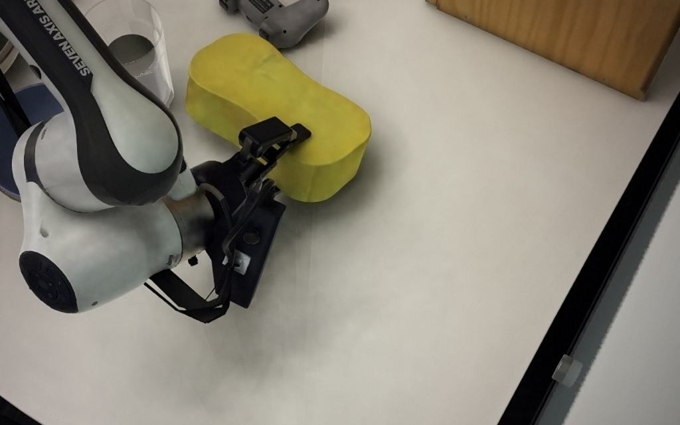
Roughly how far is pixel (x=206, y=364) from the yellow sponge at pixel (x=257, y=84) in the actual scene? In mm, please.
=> 324 mm
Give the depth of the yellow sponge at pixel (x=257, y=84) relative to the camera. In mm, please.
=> 1137 mm
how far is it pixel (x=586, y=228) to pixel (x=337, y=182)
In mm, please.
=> 295 mm
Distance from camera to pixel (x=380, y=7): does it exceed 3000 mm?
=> no
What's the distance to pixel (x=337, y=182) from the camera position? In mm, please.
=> 1127 mm
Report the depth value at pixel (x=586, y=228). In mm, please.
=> 1151 mm
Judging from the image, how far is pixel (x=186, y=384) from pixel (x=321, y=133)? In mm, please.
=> 315 mm
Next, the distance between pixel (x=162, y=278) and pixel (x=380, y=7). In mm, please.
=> 514 mm
